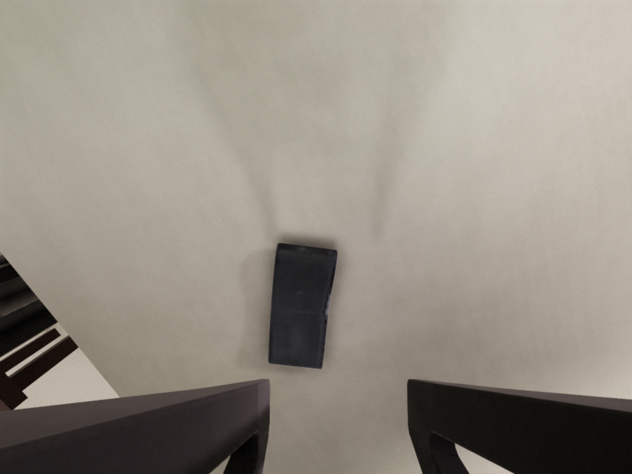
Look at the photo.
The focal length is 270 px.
Q: Is the spot at pixel (36, 71) located more distant from the camera compared to the spot at pixel (156, 338)? Yes or no?
A: no
Q: 24 cm: is the spot at pixel (486, 216) farther than that from the camera? Yes or no?
A: no
Q: how far away is the spot at pixel (200, 202) from the camera in this shot
Measure in centimetres. Round it.
A: 11 cm
Q: What's the camera depth reading for the spot at pixel (316, 271) (centimetres)? Round it.
A: 11 cm
Q: I'd like to know the distance between the spot at pixel (156, 338) and the spot at pixel (315, 60). Measure in centimetres. Round it.
A: 13 cm
Q: What depth does the camera see the spot at pixel (315, 60) at (centimetres)? Round it.
A: 9 cm
